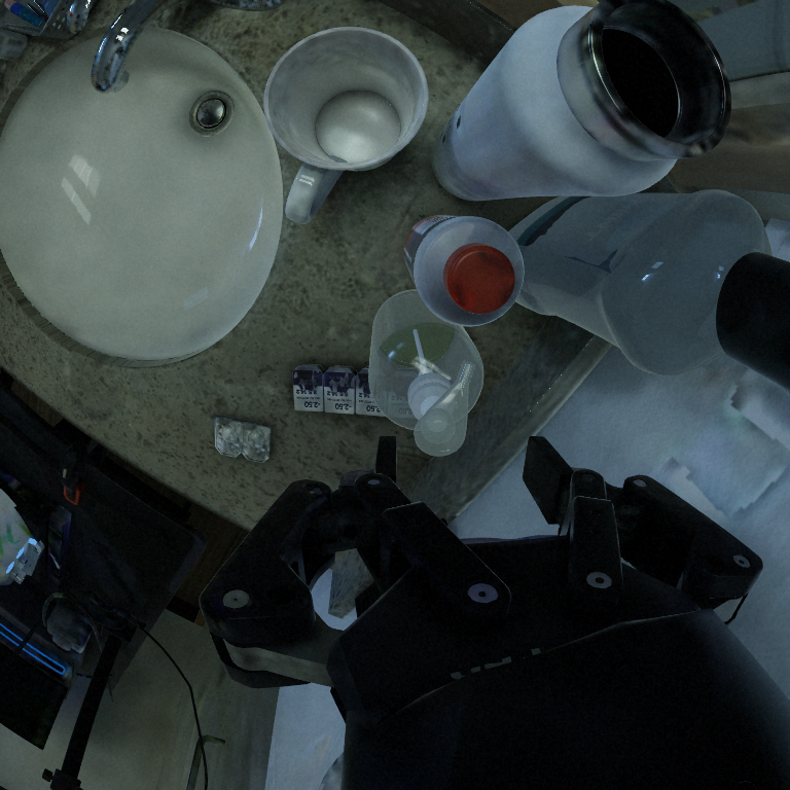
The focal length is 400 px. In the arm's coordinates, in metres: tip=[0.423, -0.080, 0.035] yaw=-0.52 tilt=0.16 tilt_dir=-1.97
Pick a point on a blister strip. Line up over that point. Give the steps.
Blister strip: at (345, 394)
Where the gripper would land: (453, 431)
Gap right in the picture ≈ -0.067 m
Gap up in the picture ≈ -0.064 m (measured in the arm's xy plane; from this camera angle, the point appears above the landing spot)
Picture right, in the arm's axes = (cos(yaw), sin(yaw)) = (cos(-0.52), sin(-0.52)) = (0.868, -0.497)
Picture up, in the arm's axes = (-sin(yaw), cos(yaw)) = (0.497, 0.868)
Move = gap right × picture right + gap up × picture up = -0.067 × (0.868, -0.497) + (-0.064) × (0.497, 0.868) = (-0.090, -0.022) m
New position = tip + move = (0.423, -0.080) + (-0.090, -0.022) = (0.333, -0.102) m
Distance to move = √((-0.090)² + (-0.022)²) = 0.093 m
Lined up before moving (within 0.02 m)? 0.093 ≥ 0.02, so no
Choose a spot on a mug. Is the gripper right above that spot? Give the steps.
Mug: at (368, 74)
Where the gripper would land: (453, 431)
Gap right in the picture ≈ -0.048 m
Gap up in the picture ≈ 0.202 m
Picture right, in the arm's axes = (cos(yaw), sin(yaw)) = (cos(-0.52), sin(-0.52)) = (0.868, -0.497)
Picture up, in the arm's axes = (-sin(yaw), cos(yaw)) = (0.497, 0.868)
Move = gap right × picture right + gap up × picture up = -0.048 × (0.868, -0.497) + 0.202 × (0.497, 0.868) = (0.059, 0.199) m
New position = tip + move = (0.423, -0.080) + (0.059, 0.199) = (0.482, 0.119) m
Distance to move = √(0.059² + 0.199²) = 0.208 m
Lined up (within 0.02 m)? 0.208 ≥ 0.02, so no
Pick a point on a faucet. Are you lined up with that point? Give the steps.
Faucet: at (105, 63)
Where the gripper would land: (453, 431)
Gap right in the picture ≈ -0.250 m
Gap up in the picture ≈ 0.241 m
Picture right, in the arm's axes = (cos(yaw), sin(yaw)) = (cos(-0.52), sin(-0.52)) = (0.868, -0.497)
Picture up, in the arm's axes = (-sin(yaw), cos(yaw)) = (0.497, 0.868)
Move = gap right × picture right + gap up × picture up = -0.250 × (0.868, -0.497) + 0.241 × (0.497, 0.868) = (-0.097, 0.333) m
New position = tip + move = (0.423, -0.080) + (-0.097, 0.333) = (0.326, 0.253) m
Distance to move = √((-0.097)² + 0.333²) = 0.347 m
Lined up (within 0.02 m)? 0.347 ≥ 0.02, so no
